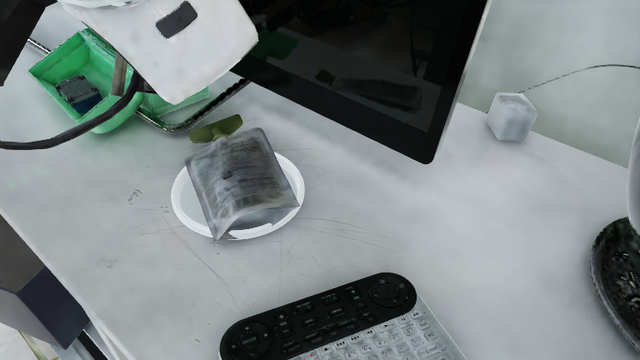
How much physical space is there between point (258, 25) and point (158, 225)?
8.72 inches

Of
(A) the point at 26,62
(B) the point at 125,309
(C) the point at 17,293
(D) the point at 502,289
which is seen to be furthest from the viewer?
(A) the point at 26,62

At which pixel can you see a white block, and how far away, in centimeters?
[515,110], 43.2 centimeters

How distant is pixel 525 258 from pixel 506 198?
0.072 m

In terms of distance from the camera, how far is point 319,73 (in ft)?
1.266

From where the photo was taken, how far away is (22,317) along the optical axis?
1.375 feet

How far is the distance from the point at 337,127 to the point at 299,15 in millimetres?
134

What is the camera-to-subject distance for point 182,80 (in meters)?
0.210

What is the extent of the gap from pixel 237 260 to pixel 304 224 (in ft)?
0.215

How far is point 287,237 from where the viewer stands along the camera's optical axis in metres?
0.331

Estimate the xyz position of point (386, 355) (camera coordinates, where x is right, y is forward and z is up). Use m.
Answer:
(0.038, 0.226, -0.100)

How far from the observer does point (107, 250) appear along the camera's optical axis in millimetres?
311

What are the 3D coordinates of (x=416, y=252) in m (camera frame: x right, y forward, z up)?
(0.080, 0.327, -0.060)

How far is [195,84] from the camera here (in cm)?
21.4

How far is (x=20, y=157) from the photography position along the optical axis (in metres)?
0.386

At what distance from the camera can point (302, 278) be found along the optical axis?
30.2cm

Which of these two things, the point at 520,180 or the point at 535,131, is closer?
the point at 520,180

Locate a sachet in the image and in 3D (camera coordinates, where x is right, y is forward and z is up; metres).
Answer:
(246, 188), at (-0.059, 0.318, -0.007)

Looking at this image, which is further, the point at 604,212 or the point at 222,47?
the point at 604,212
